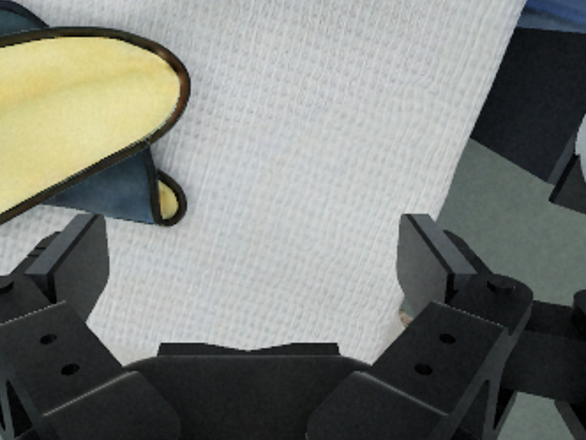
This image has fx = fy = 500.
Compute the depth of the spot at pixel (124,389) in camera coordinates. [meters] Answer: About 0.07m
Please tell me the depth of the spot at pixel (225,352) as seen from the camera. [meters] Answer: About 0.09m
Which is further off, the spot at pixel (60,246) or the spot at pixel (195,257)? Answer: The spot at pixel (195,257)
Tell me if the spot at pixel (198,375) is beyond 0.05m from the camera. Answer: Yes
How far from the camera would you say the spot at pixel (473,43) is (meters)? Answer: About 0.42m
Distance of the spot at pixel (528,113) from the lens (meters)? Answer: About 0.53m
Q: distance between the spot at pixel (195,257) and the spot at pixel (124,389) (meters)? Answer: About 0.41m
